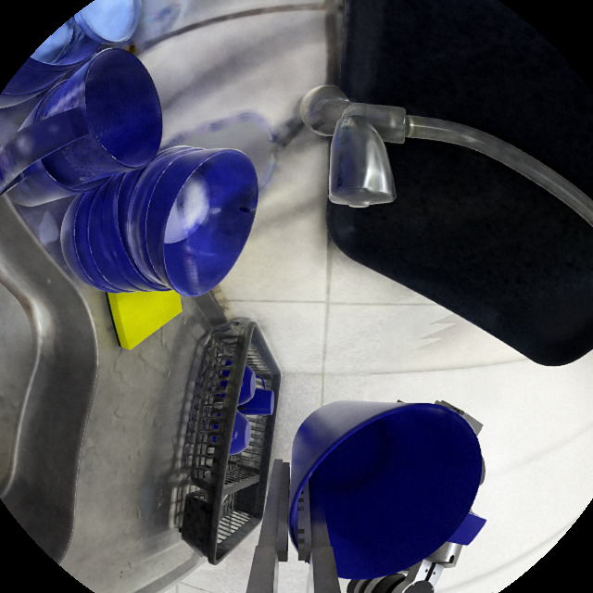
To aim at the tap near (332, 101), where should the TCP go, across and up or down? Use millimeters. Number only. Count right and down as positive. (28, -213)
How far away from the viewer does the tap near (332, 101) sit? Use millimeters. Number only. 144
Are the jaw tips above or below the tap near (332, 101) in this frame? below
